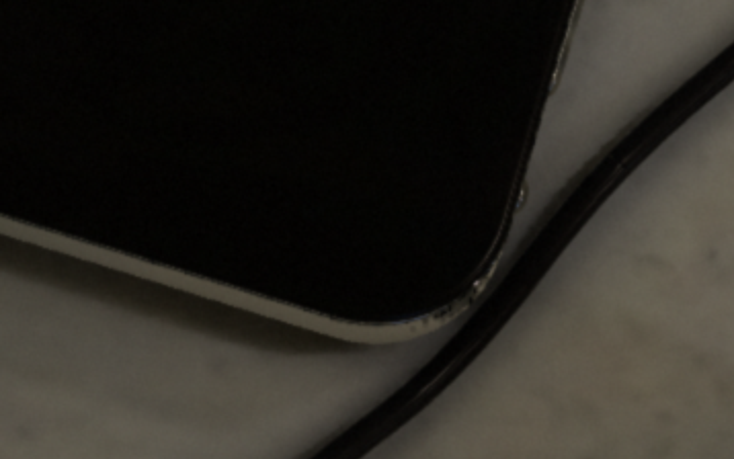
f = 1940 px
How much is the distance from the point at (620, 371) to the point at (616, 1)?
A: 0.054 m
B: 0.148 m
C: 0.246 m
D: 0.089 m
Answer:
D
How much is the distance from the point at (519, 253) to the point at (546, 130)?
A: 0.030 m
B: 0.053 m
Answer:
A
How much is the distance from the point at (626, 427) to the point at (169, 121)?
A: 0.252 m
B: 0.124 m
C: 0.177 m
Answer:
B
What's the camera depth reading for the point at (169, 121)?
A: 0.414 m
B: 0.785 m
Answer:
A
